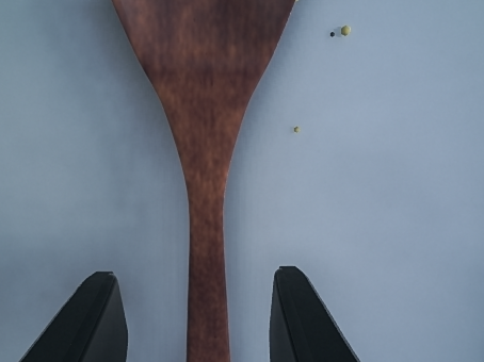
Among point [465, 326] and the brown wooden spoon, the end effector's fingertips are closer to the brown wooden spoon.
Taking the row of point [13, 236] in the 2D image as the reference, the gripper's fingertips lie below it.
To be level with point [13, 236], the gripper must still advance 27 mm.
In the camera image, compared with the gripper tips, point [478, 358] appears lower.
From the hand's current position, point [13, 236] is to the left.
